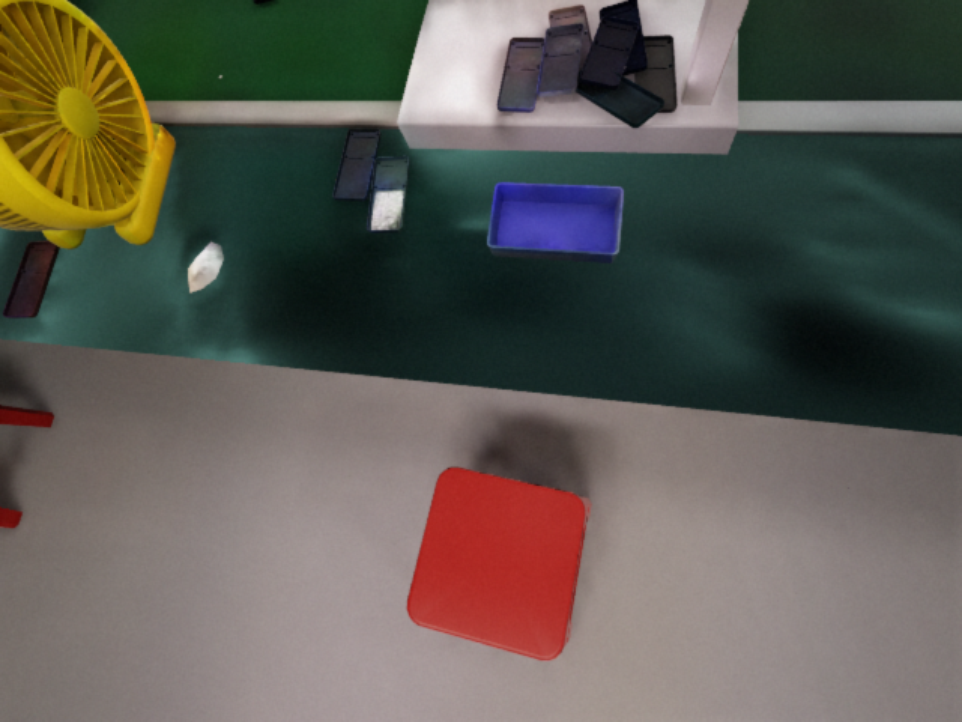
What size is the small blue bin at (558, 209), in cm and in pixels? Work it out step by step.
True size ≈ 17.0 cm
Edge pixels: (490, 217), (620, 225)
Size in pixels = √((620 - 490)² + (225 - 217)²) = 130 px
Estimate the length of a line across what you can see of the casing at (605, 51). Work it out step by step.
True size ≈ 5.4 cm
Edge pixels: (590, 46), (628, 59)
Size in pixels = √((628 - 590)² + (59 - 46)²) = 40 px
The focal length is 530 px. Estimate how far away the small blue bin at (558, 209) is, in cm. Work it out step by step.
Depth = focal length × true size / size in pixels = 530 × 17.0 / 130 = 69.3 cm
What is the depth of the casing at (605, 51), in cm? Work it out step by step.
Depth = focal length × true size / size in pixels = 530 × 5.4 / 40 = 71.5 cm
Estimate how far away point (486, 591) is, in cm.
92.2
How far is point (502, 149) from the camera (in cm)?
76.6
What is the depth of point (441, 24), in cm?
78.9
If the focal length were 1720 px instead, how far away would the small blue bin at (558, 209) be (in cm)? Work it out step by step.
Depth = focal length × true size / size in pixels = 1720 × 17.0 / 130 = 224.9 cm
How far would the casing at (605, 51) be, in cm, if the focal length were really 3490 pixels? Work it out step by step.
Depth = focal length × true size / size in pixels = 3490 × 5.4 / 40 = 471.1 cm
